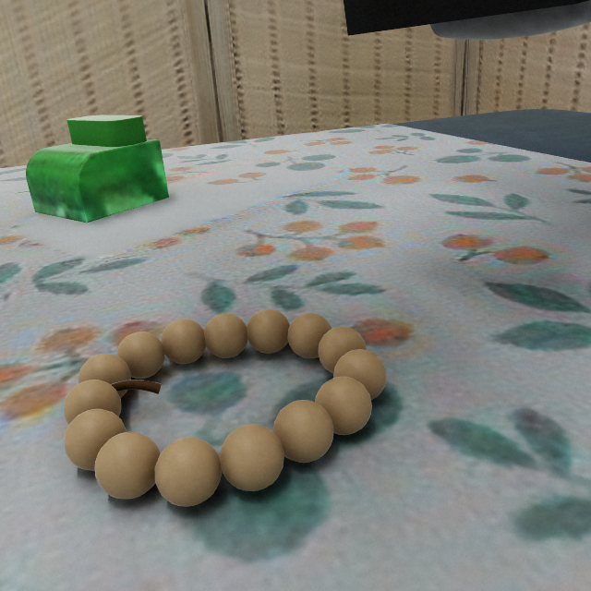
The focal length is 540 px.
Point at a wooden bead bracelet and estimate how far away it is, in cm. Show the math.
Location: (93, 449)
Opposite edges: (63, 441), (384, 365)
Size in the image = sqrt((384 - 63)**2 + (441 - 365)**2) = 330 px
Physical size ~ 8.1 cm
Depth = focal length * physical size / size in the image = 540 * 8.1 / 330 = 13.3 cm
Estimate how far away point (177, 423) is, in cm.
14.7
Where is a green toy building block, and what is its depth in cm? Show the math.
Location: (109, 186)
Opposite edges: (26, 179), (162, 156)
Size in the image = sqrt((162 - 26)**2 + (179 - 156)**2) = 138 px
Physical size ~ 9.1 cm
Depth = focal length * physical size / size in the image = 540 * 9.1 / 138 = 35.6 cm
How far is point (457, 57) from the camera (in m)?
1.02
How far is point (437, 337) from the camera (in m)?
0.18
